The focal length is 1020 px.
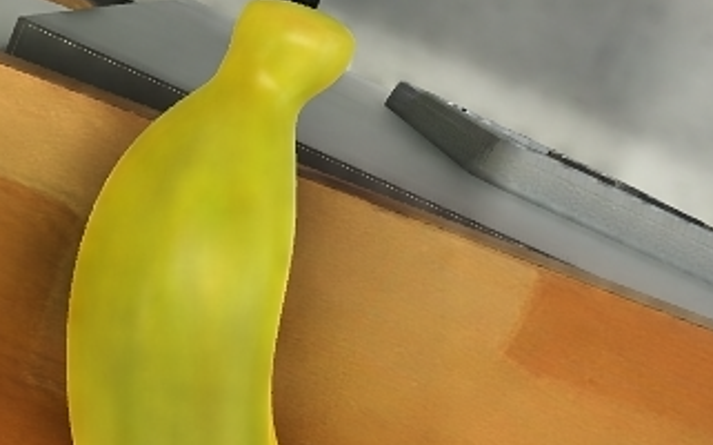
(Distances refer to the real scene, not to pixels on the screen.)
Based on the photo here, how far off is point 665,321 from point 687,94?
0.618m

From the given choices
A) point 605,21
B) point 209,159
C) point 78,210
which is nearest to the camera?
point 209,159

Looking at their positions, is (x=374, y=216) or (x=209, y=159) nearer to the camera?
(x=209, y=159)

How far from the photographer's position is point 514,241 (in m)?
0.172

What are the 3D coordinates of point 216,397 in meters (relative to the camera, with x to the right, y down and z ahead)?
(-0.017, 0.021, 0.124)

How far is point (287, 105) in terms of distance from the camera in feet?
0.434

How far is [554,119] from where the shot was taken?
29.06 inches

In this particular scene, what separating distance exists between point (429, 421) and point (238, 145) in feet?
0.200

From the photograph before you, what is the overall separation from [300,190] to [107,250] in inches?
1.43

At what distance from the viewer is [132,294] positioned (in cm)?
12.1

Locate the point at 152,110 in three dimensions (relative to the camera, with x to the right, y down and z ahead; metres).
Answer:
(-0.032, -0.017, 0.156)

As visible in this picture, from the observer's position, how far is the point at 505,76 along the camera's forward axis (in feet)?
2.388

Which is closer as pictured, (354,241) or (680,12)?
(354,241)

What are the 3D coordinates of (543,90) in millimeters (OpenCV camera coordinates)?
(129, -92, 733)

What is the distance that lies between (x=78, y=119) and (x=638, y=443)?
0.102 meters

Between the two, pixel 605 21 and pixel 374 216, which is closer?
pixel 374 216

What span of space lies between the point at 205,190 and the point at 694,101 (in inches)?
26.69

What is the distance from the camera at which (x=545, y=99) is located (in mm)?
734

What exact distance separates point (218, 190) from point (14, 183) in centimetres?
4.2

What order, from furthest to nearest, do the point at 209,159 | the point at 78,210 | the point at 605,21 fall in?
1. the point at 605,21
2. the point at 78,210
3. the point at 209,159

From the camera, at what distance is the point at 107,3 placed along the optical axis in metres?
0.650

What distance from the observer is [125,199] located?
0.413 ft

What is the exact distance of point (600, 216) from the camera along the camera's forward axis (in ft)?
0.891
